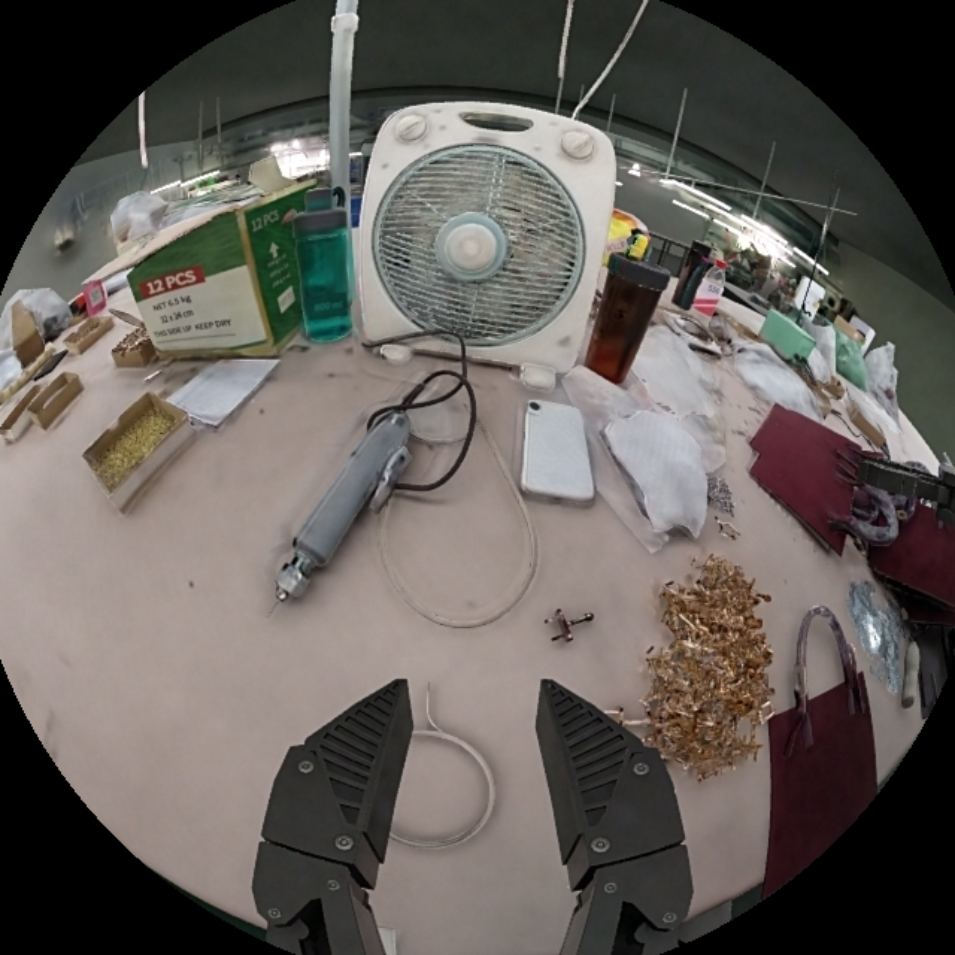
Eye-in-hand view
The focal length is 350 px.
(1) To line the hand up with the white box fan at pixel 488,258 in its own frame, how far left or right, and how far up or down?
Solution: right by 14 mm / up by 309 mm
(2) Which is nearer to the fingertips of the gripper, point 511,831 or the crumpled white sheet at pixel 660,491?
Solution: point 511,831
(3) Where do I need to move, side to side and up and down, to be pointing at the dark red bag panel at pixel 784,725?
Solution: right by 281 mm / down by 145 mm
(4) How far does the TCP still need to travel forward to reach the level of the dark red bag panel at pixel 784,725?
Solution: 40 mm
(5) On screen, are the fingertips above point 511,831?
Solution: yes
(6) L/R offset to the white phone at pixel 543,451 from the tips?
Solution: right by 70 mm
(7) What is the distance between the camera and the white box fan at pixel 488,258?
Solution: 354 mm
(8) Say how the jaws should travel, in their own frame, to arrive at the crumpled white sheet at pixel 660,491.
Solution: right by 188 mm / up by 47 mm / forward by 217 mm
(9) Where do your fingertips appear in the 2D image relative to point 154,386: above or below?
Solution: below
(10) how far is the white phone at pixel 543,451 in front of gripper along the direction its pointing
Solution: 253 mm
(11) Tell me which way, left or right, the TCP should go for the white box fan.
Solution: right
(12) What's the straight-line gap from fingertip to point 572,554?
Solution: 194 mm
